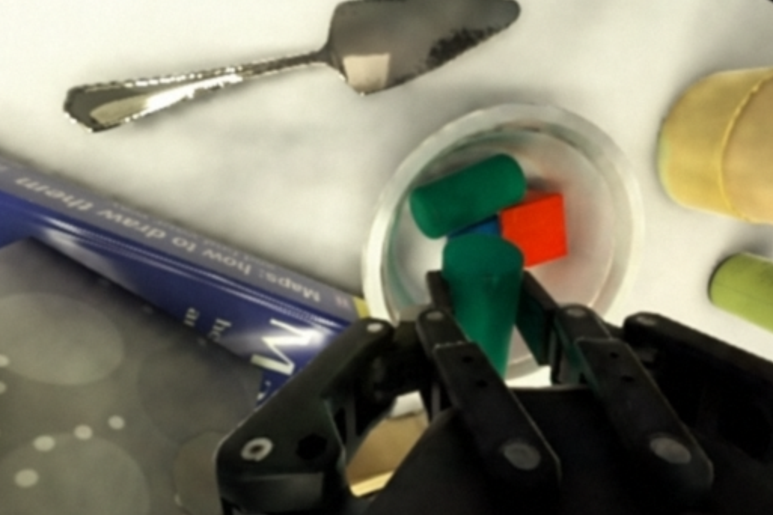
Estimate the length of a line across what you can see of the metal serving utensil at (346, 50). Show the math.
Real size ~ 22.8 cm
Edge pixels: (69, 119), (519, 7)
Size in the image = sqrt((519 - 69)**2 + (119 - 7)**2) = 464 px
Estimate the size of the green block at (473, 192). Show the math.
Real size ~ 6.6 cm
Edge pixels: (413, 218), (522, 172)
Size in the image = sqrt((522 - 413)**2 + (218 - 172)**2) = 118 px
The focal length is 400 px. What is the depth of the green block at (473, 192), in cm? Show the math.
Depth = focal length * real size / size in the image = 400 * 6.6 / 118 = 22.4 cm
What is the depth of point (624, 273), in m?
0.225
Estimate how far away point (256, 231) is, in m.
0.230
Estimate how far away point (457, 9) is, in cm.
22.1
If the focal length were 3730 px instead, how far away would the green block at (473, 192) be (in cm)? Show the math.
Depth = focal length * real size / size in the image = 3730 * 6.6 / 118 = 208.6 cm
